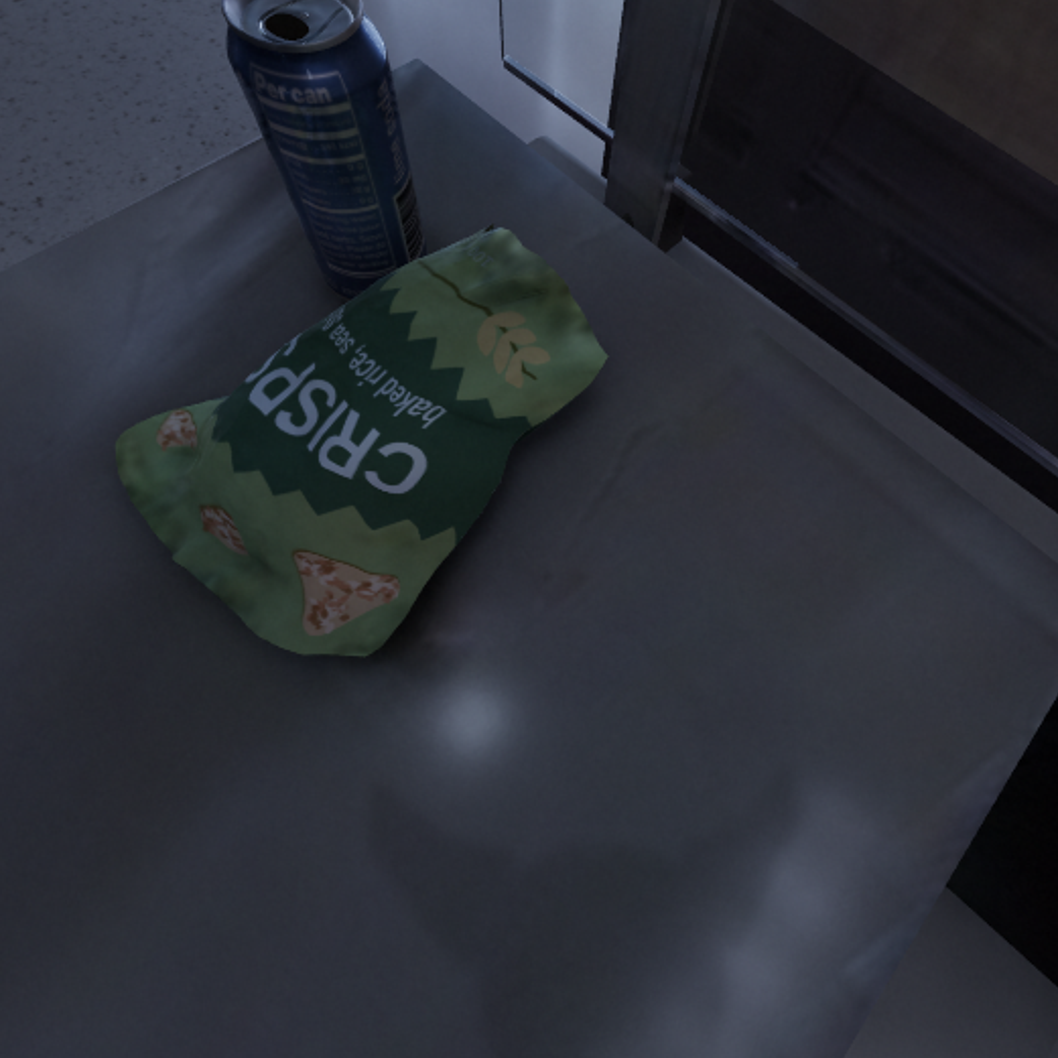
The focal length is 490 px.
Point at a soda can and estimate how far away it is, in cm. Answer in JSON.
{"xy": [340, 59], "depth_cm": 20.0}
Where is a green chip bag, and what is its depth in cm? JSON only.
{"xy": [431, 390], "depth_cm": 23.0}
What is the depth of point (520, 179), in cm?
34.4
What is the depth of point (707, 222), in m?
0.789
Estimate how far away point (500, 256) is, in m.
0.241
